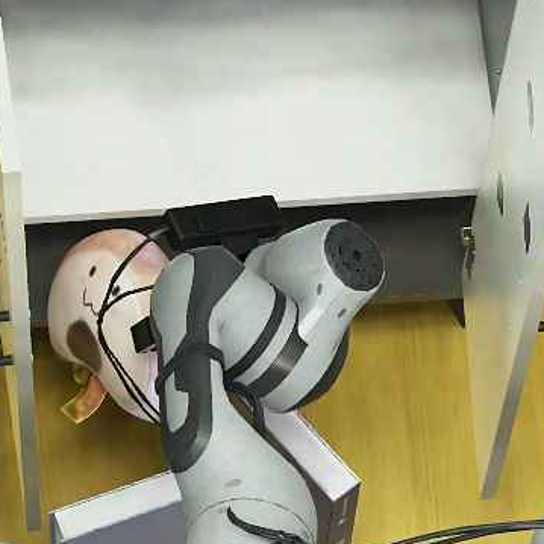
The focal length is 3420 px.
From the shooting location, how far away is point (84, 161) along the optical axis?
134.11 inches

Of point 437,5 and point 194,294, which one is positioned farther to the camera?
point 437,5

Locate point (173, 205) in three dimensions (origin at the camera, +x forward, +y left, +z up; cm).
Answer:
(338.9, 9.7, 6.6)

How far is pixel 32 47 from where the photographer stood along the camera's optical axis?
346.1 cm

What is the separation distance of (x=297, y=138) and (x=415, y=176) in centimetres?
12.4

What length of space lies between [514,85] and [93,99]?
51.3 cm

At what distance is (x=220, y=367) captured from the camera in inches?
117.55

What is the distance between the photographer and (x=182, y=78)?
11.327 ft

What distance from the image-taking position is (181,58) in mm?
3462

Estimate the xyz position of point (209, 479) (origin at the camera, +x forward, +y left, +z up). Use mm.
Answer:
(2906, 53, -176)

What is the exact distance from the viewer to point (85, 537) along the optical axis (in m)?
3.330

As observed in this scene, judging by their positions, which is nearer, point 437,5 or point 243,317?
point 243,317

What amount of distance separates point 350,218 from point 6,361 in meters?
0.588

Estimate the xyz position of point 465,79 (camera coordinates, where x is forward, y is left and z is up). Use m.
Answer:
(3.464, -0.196, 0.194)

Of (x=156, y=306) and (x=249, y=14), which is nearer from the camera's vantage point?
(x=156, y=306)

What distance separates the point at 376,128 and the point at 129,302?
12.35 inches

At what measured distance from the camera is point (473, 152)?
3.428m

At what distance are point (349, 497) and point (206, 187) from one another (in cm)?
33.9

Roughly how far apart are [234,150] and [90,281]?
7.71 inches

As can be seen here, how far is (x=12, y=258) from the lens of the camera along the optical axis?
9.462 ft

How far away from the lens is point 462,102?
135.94 inches
